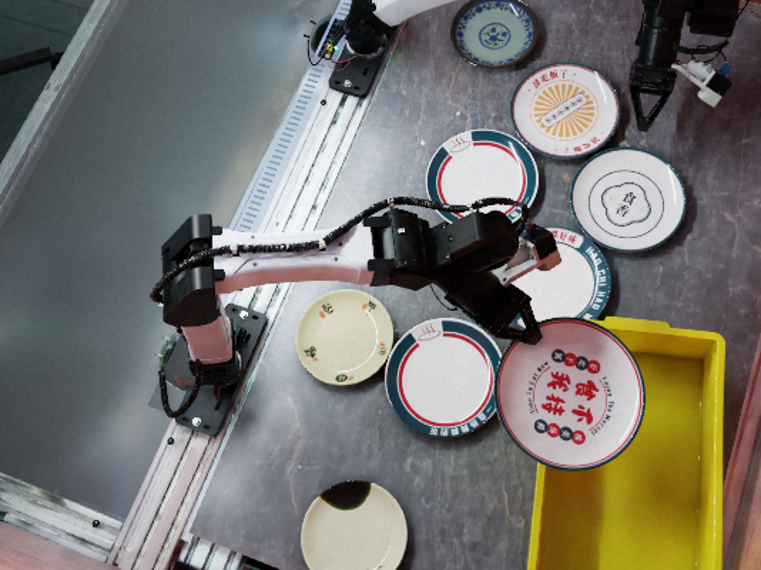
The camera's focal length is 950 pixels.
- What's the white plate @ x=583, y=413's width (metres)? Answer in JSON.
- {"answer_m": 0.20}
